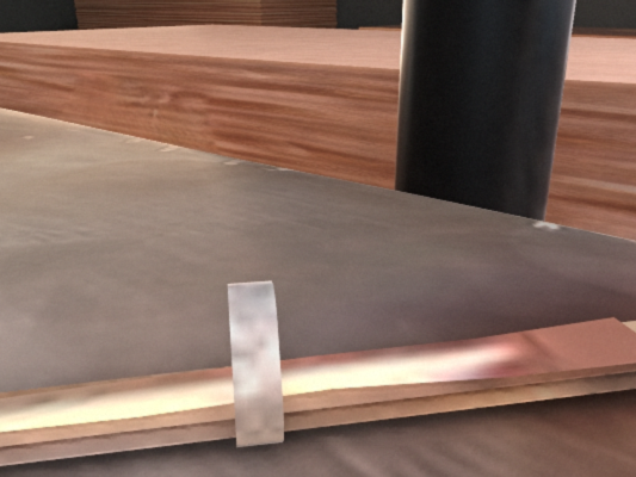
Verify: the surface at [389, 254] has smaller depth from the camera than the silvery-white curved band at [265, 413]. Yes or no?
no
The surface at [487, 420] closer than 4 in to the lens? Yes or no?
no
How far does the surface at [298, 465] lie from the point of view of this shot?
6.5 in
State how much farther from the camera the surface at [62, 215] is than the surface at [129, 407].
7.2 in
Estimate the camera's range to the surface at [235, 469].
6.4 in
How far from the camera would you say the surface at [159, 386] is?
7.1 in
